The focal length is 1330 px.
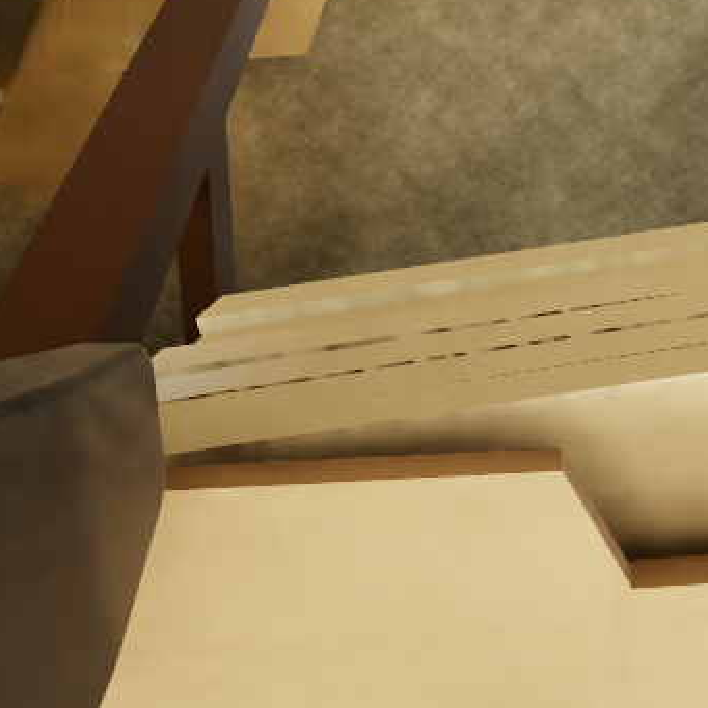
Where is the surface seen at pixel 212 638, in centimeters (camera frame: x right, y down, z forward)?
(-1.2, 2.4, 11.5)

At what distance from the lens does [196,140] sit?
619 mm

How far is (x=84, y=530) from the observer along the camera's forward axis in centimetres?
6.9

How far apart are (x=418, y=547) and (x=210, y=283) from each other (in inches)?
25.69

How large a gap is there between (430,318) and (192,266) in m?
0.620

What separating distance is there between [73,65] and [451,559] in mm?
839

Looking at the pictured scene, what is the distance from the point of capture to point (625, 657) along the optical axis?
0.370 feet

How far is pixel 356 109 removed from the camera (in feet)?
2.972

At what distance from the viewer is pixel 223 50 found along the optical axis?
677mm

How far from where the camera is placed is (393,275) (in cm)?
14.7

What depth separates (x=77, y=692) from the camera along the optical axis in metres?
0.070

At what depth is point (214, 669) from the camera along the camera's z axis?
117 mm

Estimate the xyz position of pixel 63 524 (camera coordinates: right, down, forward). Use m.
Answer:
(-0.014, 0.008, 0.067)

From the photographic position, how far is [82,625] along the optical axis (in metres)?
0.070

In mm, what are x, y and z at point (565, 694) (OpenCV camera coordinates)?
(18, 30, 116)

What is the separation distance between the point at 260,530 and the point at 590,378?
0.106 ft
